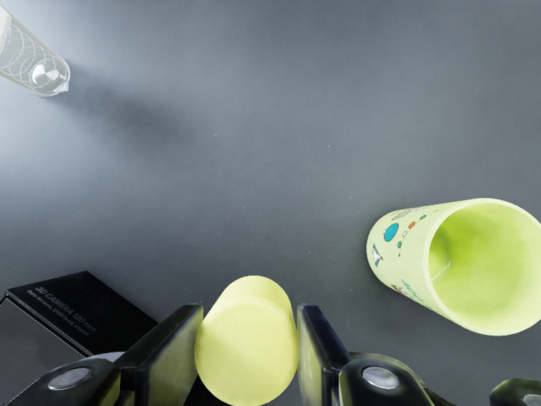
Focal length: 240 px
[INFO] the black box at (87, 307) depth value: 0.20 m.
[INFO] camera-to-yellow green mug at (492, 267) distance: 0.19 m.
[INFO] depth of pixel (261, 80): 0.27 m.
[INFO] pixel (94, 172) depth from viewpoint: 0.26 m.
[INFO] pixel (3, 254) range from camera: 0.25 m.
